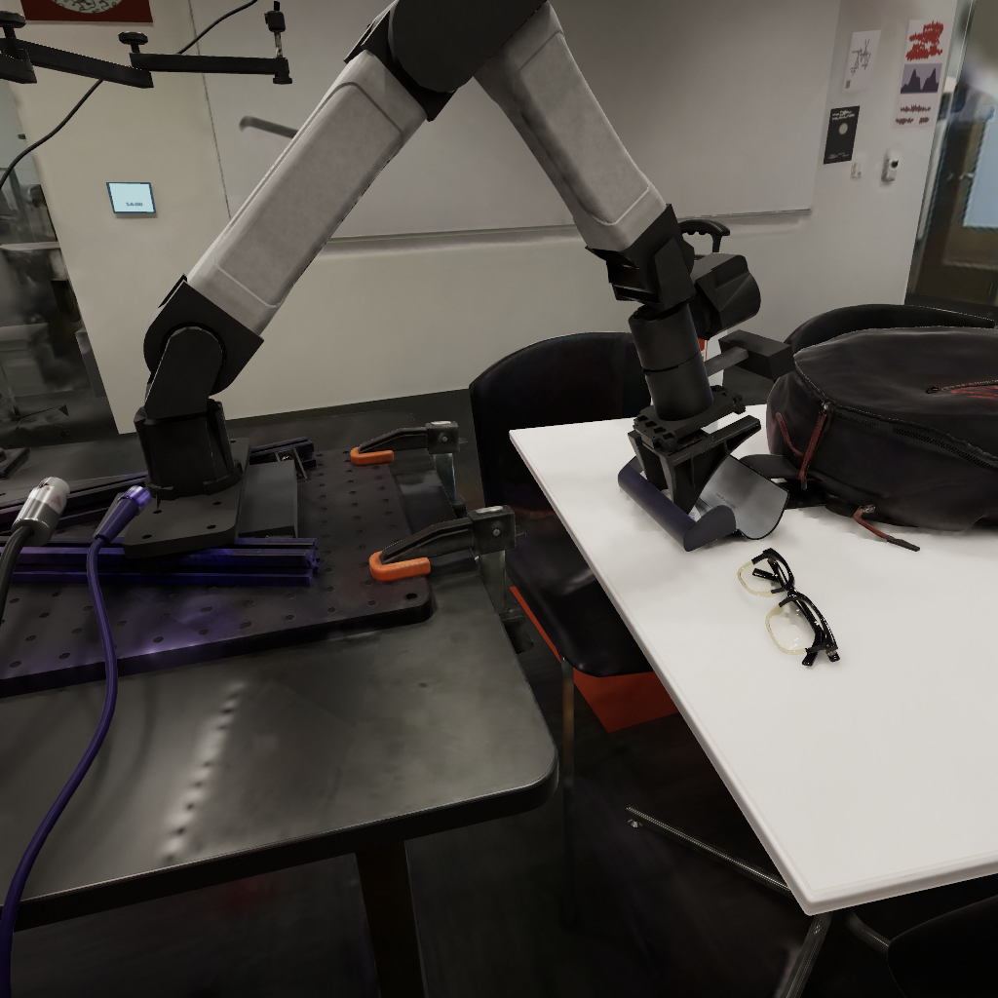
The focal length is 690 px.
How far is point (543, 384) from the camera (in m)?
1.22
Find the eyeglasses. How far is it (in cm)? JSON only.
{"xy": [794, 637], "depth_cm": 52.3}
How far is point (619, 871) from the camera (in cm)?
115.2
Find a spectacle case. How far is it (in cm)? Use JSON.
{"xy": [759, 510], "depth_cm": 71.0}
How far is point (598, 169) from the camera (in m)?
0.55
